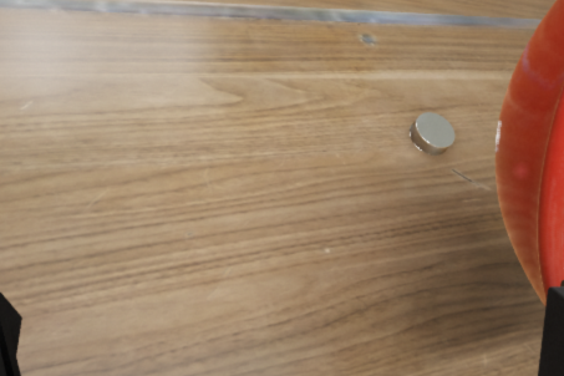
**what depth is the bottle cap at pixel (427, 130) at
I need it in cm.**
37

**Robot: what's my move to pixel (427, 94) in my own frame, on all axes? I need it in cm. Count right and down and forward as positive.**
12, -4, 35

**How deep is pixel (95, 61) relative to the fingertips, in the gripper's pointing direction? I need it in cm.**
27

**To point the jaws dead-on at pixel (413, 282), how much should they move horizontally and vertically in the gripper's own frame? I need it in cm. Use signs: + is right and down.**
8, 9

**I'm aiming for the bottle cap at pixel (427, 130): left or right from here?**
right

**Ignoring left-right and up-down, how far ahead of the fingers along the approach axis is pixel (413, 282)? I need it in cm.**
22

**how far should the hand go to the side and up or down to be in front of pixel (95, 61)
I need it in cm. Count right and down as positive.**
-16, -7

